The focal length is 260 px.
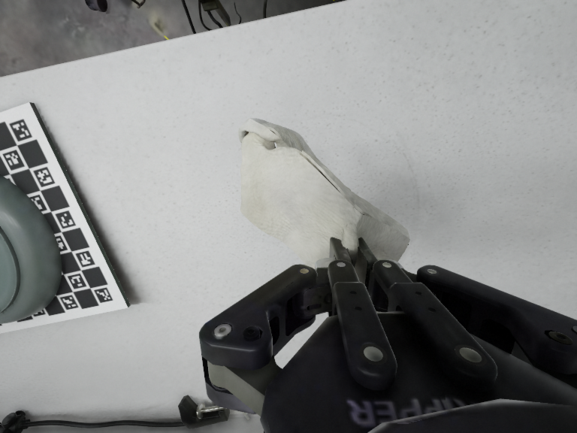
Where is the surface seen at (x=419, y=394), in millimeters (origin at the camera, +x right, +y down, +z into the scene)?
(33, 44, 65)

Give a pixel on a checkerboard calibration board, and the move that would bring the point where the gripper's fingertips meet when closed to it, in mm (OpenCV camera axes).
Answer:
(86, 253), offset (-323, 31, 200)

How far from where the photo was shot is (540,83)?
0.29 metres

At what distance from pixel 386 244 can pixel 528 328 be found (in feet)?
0.33

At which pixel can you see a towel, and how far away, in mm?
[314, 213], 167 mm

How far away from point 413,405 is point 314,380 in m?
0.02

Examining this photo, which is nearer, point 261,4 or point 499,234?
point 499,234

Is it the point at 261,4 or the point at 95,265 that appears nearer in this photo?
the point at 95,265

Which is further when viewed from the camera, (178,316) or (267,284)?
(178,316)

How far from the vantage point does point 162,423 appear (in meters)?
0.50

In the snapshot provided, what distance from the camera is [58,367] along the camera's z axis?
489 millimetres

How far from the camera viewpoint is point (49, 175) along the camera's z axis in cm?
34.2

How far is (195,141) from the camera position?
0.33 meters

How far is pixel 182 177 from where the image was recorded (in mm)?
346

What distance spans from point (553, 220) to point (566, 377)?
37.4 centimetres

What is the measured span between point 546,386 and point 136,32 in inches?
55.81

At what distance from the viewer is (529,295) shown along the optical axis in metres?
0.38

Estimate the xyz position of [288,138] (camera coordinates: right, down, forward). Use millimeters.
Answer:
(0, -53, 178)

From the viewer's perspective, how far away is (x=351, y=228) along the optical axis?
0.500 feet
